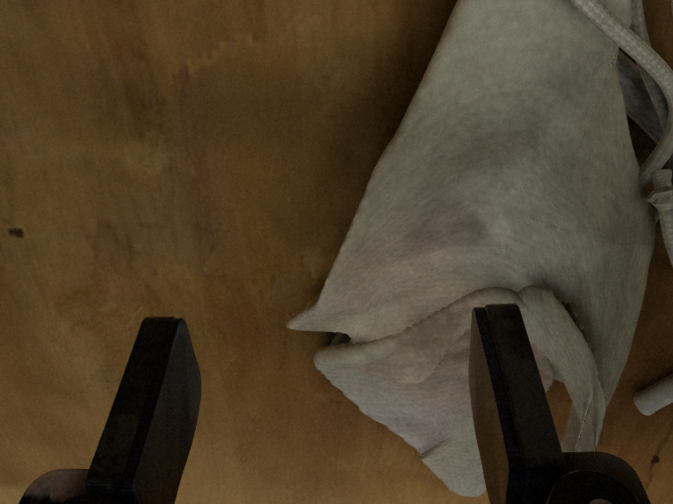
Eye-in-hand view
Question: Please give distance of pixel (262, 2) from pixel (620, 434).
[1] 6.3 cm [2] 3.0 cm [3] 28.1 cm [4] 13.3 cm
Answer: 3

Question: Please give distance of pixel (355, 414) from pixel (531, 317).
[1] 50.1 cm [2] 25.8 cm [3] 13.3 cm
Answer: 3

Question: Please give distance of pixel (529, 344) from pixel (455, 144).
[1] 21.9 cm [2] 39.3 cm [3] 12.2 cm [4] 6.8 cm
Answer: 3

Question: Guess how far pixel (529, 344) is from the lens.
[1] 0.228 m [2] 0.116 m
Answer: 2

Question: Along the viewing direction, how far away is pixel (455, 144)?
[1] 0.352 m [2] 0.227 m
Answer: 2

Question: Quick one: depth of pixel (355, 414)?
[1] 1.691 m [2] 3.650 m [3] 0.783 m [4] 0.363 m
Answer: 4

